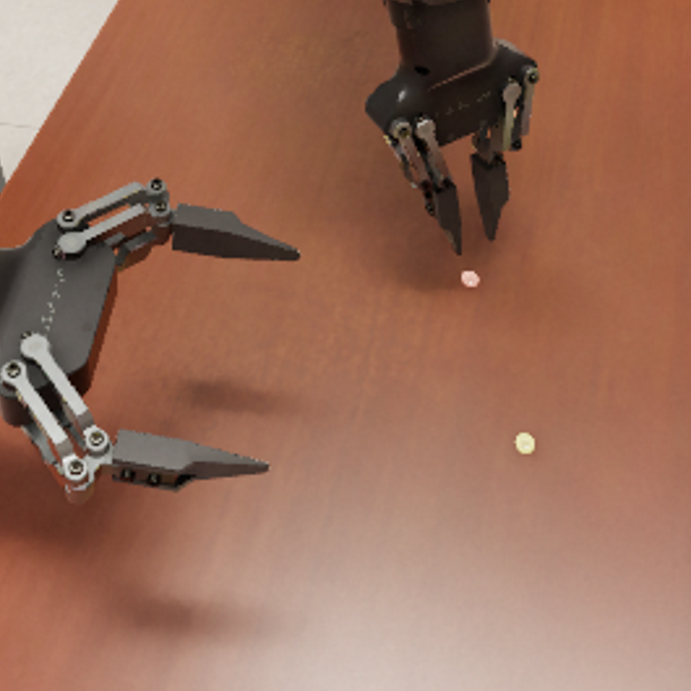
does the spot at 173,183 sit further than 52cm away from the lens
True or false?
true

Say which is more distant from the camera: the spot at 541,45 or the spot at 136,470.
The spot at 541,45 is the more distant one.

Is the spot at 462,131 set back farther from the camera than the spot at 387,165? True or false?
false

Quick check: how far is the spot at 136,470 from the spot at 387,165? Round it.
Roughly 35cm in a straight line.

Can you tell if the spot at 470,342 is more than 30cm away from the camera? True or false?
true

How much distance separates the camera from the spot at 11,194? Round it.
Estimated at 69cm.

Any idea how far the spot at 11,194 is from the spot at 462,131? Round it.
My estimate is 35cm.

